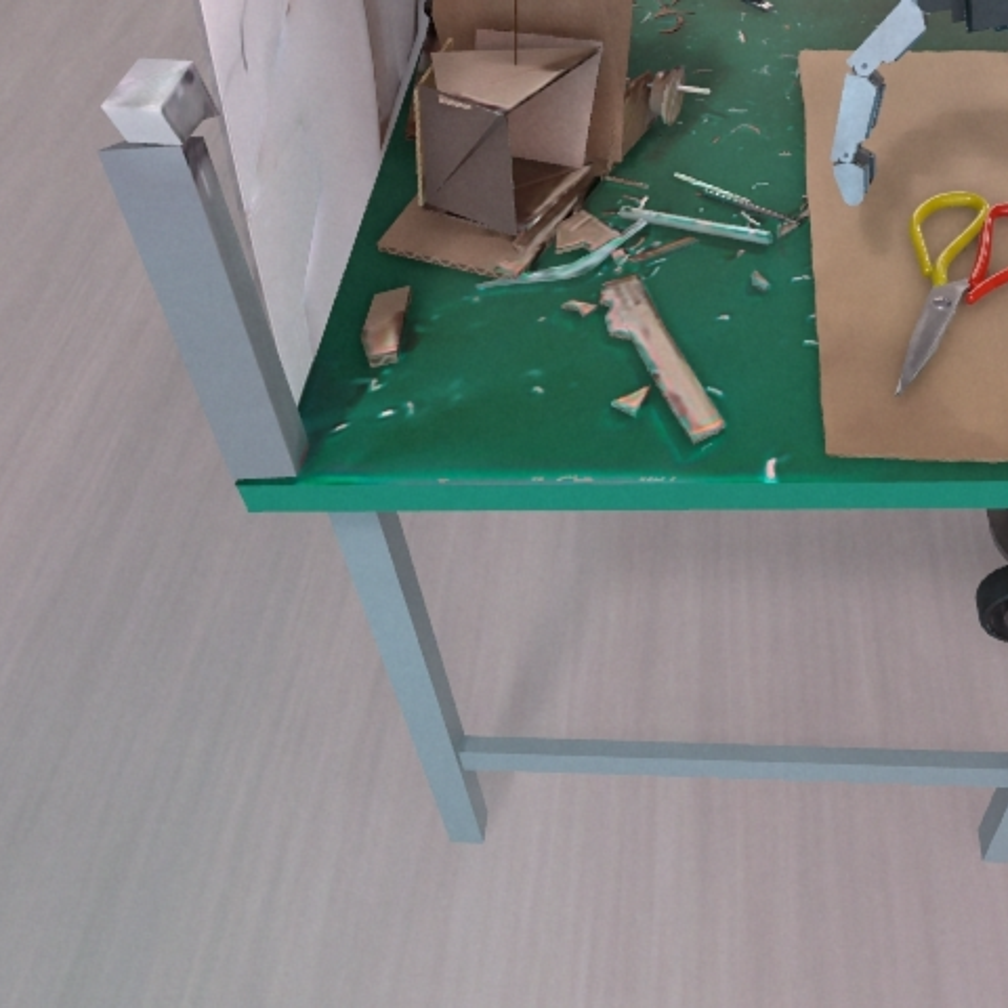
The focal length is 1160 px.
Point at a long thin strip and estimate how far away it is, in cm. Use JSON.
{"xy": [731, 229], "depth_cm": 97.2}
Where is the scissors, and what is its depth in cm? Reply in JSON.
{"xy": [943, 305], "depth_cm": 88.9}
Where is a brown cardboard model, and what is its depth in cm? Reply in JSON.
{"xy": [530, 89], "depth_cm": 88.3}
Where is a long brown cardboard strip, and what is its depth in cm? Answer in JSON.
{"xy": [622, 316], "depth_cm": 91.3}
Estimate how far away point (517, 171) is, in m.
0.999
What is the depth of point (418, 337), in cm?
91.4
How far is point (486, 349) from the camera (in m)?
0.902
